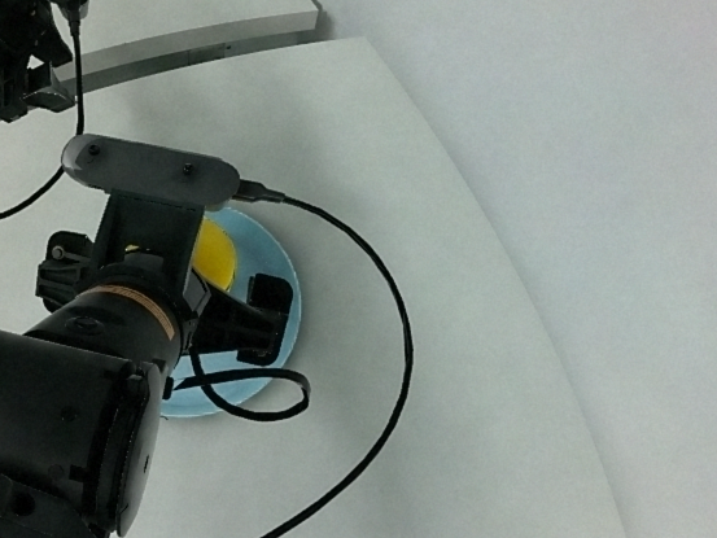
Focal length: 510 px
[INFO] the spot at pixel (370, 156) observed depth: 51.4 centimeters
[INFO] the spot at pixel (530, 339) observed depth: 47.4 centimeters
[INFO] the spot at pixel (22, 134) observed depth: 42.5 centimeters
[INFO] the spot at pixel (56, 248) observed depth: 26.4 centimeters
[INFO] the spot at pixel (393, 459) observed depth: 39.0 centimeters
